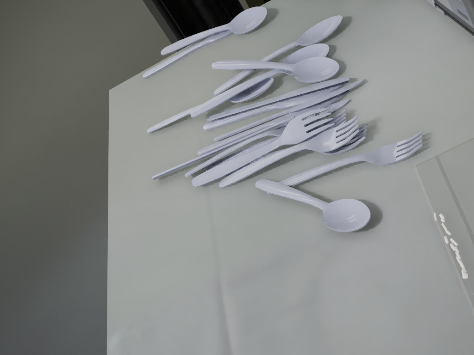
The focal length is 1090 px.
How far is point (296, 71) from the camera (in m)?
1.042
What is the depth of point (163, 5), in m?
1.469
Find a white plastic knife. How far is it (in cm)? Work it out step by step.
Location: (277, 115)
Opposite edges: (214, 140), (363, 82)
Span in the image = √((363 − 214)² + (140 − 82)²) = 160 px
Real span ≈ 15.3 cm
Distance from the camera = focal length × real span ÷ span in the image = 1090 × 15.3 ÷ 160 = 104.2 cm
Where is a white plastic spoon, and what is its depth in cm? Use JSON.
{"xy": [308, 67], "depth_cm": 104.2}
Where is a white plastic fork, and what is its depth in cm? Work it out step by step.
Location: (292, 130)
Opposite edges: (192, 185), (330, 112)
Span in the image = √((330 − 192)² + (185 − 112)²) = 156 px
Real span ≈ 14.5 cm
Distance from the camera = focal length × real span ÷ span in the image = 1090 × 14.5 ÷ 156 = 101.3 cm
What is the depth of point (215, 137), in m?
1.037
